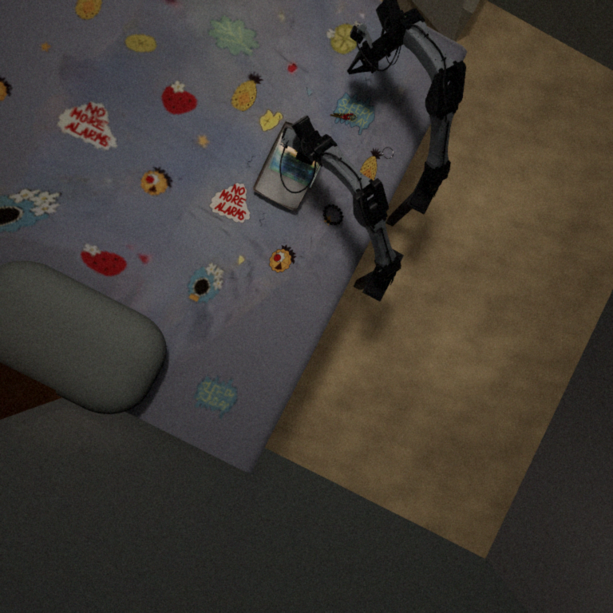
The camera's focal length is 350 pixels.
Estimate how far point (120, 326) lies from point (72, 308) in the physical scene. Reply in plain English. My estimate is 16.7cm.
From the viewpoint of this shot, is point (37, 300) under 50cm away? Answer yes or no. no
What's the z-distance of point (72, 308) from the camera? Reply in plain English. It's 117.3cm away.
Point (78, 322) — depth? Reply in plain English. 116.7cm, roughly.
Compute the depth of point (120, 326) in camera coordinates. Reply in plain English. I'd estimate 118.5cm.
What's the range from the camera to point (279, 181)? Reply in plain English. 137.8cm.
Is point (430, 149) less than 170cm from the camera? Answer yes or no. yes
